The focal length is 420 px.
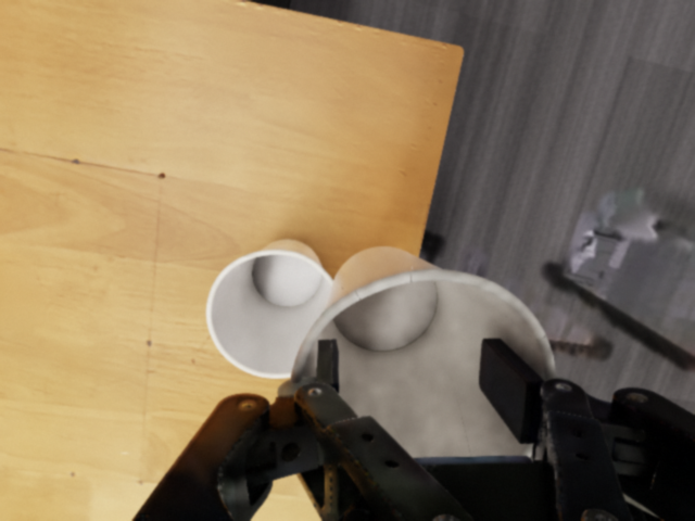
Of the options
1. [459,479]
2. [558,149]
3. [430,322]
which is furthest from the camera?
[558,149]

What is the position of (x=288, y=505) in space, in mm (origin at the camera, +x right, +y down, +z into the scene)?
(-62, 255, 441)

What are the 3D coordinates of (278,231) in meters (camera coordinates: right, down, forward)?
(-0.060, -0.025, 0.371)

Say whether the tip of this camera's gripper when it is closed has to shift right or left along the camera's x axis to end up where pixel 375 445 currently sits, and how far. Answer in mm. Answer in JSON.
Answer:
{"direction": "left", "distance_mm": 18}

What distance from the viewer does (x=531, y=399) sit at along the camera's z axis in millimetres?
132

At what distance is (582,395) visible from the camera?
120mm

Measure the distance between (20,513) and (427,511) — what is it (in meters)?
0.530

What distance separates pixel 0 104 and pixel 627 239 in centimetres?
151.0

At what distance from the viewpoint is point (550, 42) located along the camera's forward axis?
1.164 meters

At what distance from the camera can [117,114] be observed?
34.0 cm

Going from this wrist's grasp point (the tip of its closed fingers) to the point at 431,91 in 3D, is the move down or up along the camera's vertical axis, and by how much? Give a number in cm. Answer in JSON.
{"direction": "up", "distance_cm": 17.8}

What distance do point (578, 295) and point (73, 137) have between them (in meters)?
1.410

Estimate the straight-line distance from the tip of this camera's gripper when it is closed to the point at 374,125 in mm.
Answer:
237

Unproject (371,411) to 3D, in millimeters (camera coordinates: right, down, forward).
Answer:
(11, 69, 194)

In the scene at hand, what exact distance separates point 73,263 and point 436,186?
3.370 ft

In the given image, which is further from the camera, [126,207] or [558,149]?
[558,149]

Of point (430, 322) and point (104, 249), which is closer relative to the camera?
point (430, 322)

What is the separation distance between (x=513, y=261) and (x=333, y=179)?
1.085 meters

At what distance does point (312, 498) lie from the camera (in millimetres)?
113

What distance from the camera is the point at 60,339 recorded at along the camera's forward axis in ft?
1.253

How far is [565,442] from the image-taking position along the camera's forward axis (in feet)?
0.305

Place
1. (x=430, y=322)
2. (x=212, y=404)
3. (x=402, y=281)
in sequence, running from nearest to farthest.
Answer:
(x=402, y=281) → (x=430, y=322) → (x=212, y=404)

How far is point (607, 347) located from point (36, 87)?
5.253 ft

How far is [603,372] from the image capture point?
4.690ft

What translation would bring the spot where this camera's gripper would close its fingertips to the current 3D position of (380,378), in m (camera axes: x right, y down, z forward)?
(-0.006, 0.023, 0.048)

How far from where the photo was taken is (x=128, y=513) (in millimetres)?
431

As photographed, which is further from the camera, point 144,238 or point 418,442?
point 144,238
